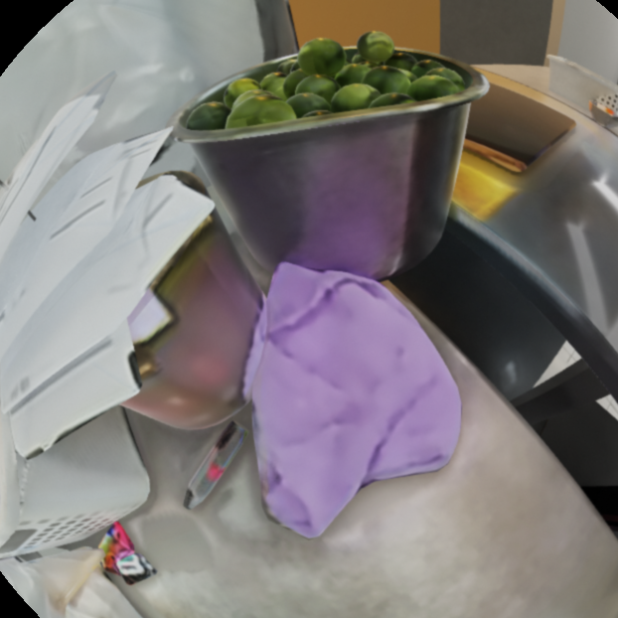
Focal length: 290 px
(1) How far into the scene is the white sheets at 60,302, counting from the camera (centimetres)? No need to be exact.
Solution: Estimated at 8 centimetres.
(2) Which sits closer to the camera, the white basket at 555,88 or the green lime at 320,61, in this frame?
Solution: The green lime sits closer.
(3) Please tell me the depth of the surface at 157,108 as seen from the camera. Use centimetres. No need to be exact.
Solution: Close to 14 centimetres.
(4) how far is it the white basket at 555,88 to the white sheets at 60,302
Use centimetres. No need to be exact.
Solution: About 96 centimetres apart.
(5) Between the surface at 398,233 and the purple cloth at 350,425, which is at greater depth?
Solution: Looks like the surface at 398,233.
